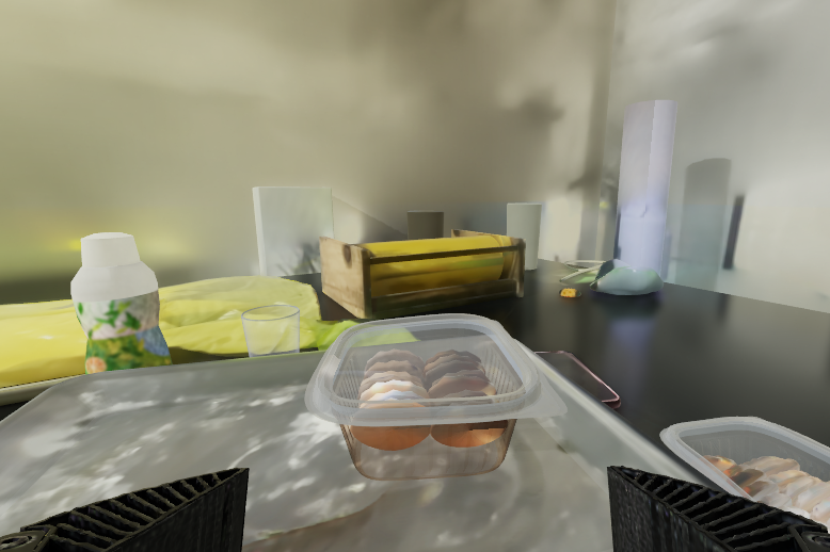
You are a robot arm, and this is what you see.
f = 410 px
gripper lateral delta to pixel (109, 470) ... Left by 171 mm
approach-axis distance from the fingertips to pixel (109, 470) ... 79 mm
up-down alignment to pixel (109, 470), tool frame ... Down by 18 mm
